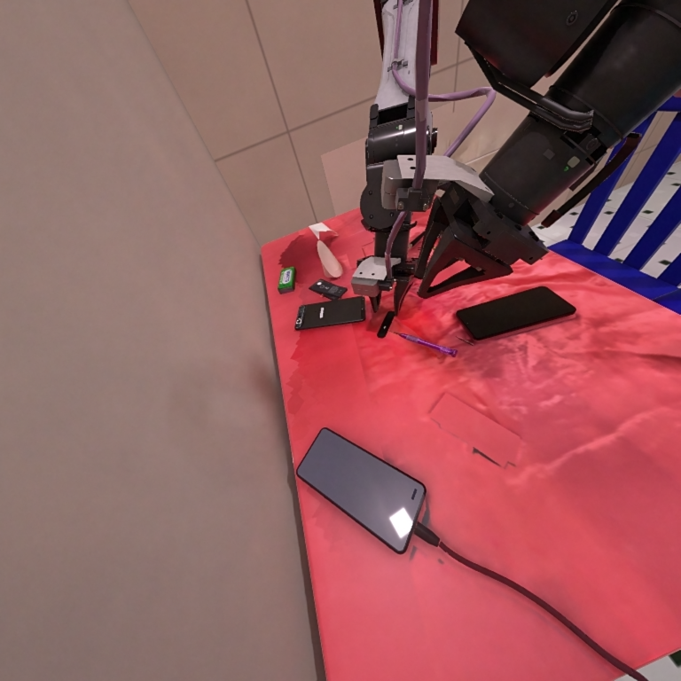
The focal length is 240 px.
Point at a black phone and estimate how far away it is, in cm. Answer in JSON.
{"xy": [524, 313], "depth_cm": 38.9}
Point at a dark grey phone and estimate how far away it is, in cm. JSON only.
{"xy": [344, 482], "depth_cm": 29.5}
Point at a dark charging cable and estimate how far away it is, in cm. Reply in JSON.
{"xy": [627, 669], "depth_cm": 17.8}
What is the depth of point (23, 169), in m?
0.15
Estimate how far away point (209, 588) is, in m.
0.16
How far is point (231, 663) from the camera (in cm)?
15.2
